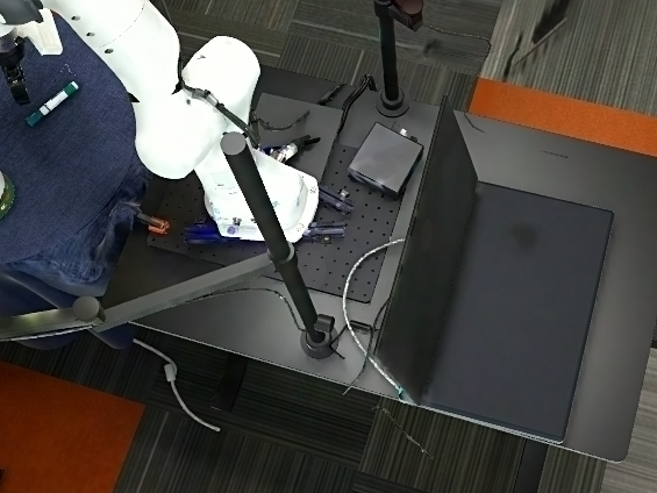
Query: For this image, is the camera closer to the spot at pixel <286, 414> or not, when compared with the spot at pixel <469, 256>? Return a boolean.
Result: false
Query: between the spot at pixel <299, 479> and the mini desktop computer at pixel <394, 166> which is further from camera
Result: spot at pixel <299, 479>
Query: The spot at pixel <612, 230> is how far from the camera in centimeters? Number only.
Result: 172
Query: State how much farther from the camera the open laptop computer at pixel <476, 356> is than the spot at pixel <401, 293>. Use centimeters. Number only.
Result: 21
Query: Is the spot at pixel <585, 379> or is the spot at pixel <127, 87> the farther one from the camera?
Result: spot at pixel <585, 379>
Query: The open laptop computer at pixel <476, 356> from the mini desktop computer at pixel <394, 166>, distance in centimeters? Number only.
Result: 40
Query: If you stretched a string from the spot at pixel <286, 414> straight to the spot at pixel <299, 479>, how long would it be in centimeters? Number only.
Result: 18
